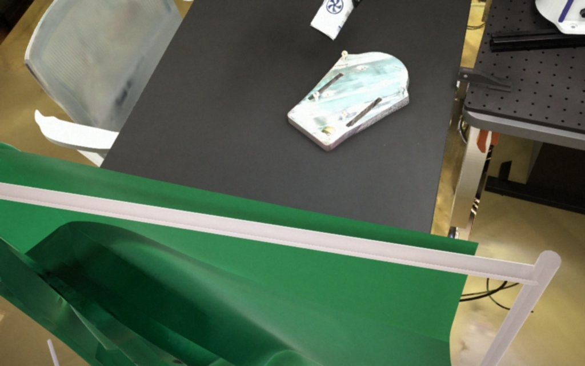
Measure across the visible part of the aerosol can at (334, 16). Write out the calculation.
Physical size ≈ 6.0 cm
Endpoints: (319, 7), (344, 22)
Size in the image = √((344 - 319)² + (22 - 7)²) = 29 px
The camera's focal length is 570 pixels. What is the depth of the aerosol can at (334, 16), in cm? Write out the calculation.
Distance = focal length × physical size / size in the image = 570 × 6.0 / 29 = 117.9 cm
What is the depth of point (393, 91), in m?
1.200
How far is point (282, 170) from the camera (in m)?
1.141
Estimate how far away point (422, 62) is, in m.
1.269
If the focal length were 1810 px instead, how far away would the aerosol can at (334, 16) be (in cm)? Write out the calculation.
Distance = focal length × physical size / size in the image = 1810 × 6.0 / 29 = 374.5 cm
